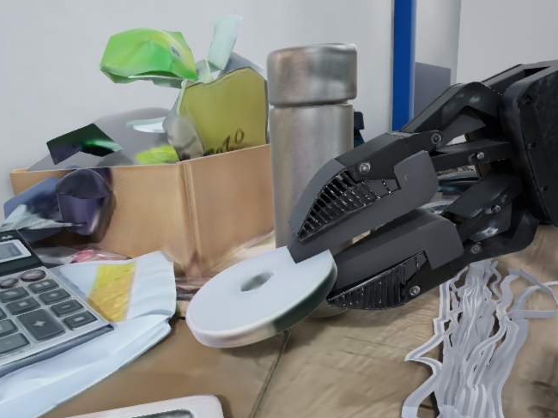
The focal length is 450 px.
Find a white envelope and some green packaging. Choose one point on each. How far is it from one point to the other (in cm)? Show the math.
White envelope: pixel (149, 285), depth: about 37.3 cm
Green packaging: pixel (170, 49), depth: about 42.5 cm
Offset across the image: about 21.7 cm
Depth offset = 42.5 - 37.3 = 5.2 cm
Straight-line distance = sqrt(offset across the image^2 + depth offset^2) = sqrt(21.7^2 + 5.2^2) = 22.3 cm
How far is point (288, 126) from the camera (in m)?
0.31
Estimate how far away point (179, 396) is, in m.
0.26
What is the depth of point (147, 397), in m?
0.26
